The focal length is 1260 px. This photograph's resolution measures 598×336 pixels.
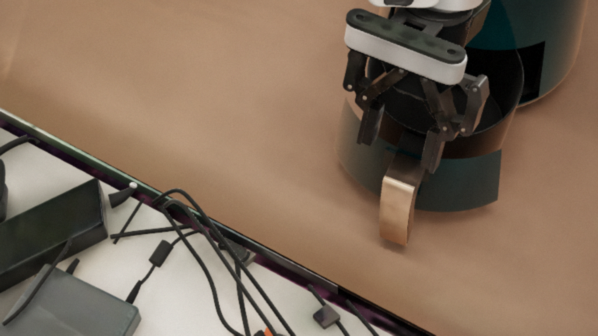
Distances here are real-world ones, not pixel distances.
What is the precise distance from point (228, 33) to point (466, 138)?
395mm

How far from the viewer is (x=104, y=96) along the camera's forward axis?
5.172 feet

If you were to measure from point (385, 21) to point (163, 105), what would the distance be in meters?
0.466

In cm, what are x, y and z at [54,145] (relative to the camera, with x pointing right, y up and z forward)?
(-30.2, 2.7, 156.0)

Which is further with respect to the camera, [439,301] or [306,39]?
[306,39]

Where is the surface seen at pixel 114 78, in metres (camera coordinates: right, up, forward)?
(-0.232, 0.112, 1.589)

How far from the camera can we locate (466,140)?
1.371 meters

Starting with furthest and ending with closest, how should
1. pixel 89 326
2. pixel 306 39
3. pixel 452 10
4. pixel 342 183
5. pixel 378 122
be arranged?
pixel 306 39 → pixel 342 183 → pixel 89 326 → pixel 378 122 → pixel 452 10

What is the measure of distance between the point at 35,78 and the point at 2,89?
4.3 cm

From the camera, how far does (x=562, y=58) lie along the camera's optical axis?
1.478 meters

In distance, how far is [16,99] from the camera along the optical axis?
1.575 m

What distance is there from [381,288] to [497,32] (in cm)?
31.4

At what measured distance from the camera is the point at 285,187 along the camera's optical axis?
1.504 meters

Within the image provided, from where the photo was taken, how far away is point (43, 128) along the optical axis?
60.98 inches

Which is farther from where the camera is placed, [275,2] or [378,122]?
[275,2]

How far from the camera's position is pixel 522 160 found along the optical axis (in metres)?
1.509

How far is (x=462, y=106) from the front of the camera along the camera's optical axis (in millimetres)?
1506
